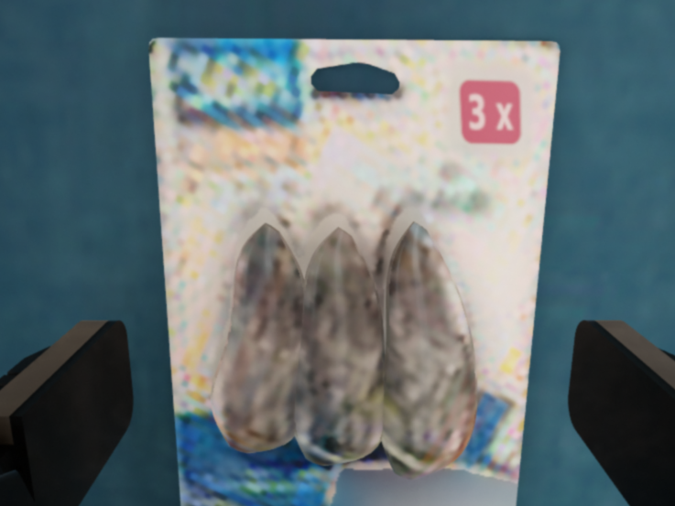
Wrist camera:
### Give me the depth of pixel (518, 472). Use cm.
21.8 cm from the camera.

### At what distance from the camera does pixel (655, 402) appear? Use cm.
Maybe 8.4 cm.

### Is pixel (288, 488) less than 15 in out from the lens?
Yes.

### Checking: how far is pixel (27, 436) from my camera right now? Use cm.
Pixel (27, 436) sits about 7.6 cm away.

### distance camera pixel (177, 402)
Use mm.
That's 209 mm.

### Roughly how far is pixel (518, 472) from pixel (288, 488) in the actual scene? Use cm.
About 8.5 cm.

